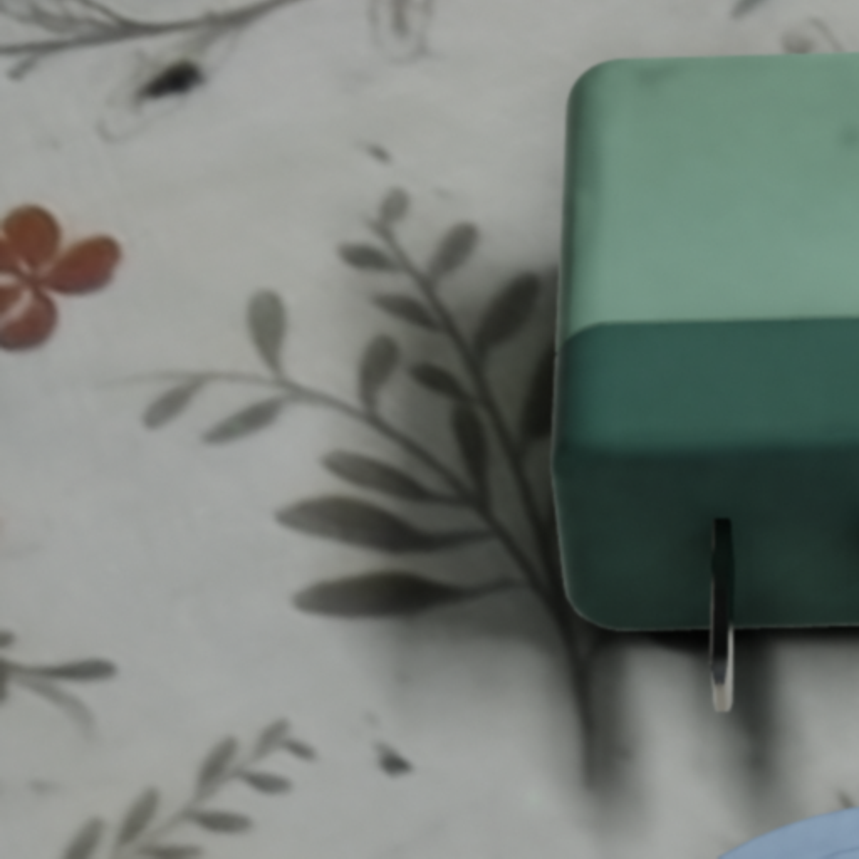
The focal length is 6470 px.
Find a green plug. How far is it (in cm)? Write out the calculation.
Position in the image: (728, 302)
Opposite edges: (785, 53), (800, 627)
Span in the image = √((800 − 785)² + (627 − 53)²) = 574 px
Real span ≈ 5.0 cm
Distance = focal length × real span ÷ span in the image = 6470 × 5.0 ÷ 574 = 56.4 cm
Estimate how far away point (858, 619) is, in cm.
54.9
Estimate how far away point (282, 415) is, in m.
0.572
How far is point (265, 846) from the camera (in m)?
0.539
